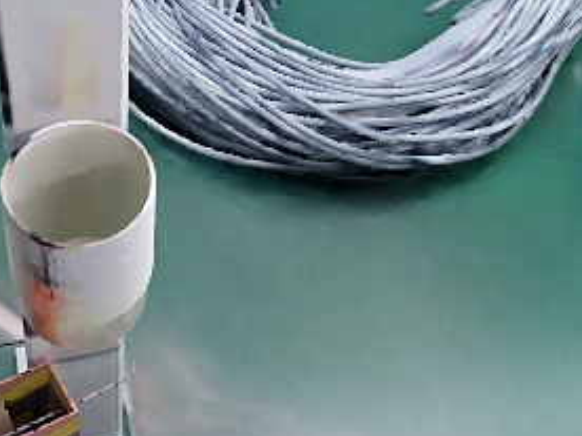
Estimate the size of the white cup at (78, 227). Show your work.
True span: about 11.6 cm
Edge pixels: (78, 120), (78, 351)
Span in pixels = 351 - 120 = 231 px
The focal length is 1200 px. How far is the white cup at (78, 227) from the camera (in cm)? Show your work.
Depth = focal length * true span / span in pixels = 1200 * 11.6 / 231 = 60.3 cm
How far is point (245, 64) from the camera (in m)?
0.972
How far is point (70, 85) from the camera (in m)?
0.560
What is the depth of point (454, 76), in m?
0.955
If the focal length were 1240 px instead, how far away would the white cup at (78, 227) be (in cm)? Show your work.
Depth = focal length * true span / span in pixels = 1240 * 11.6 / 231 = 62.3 cm
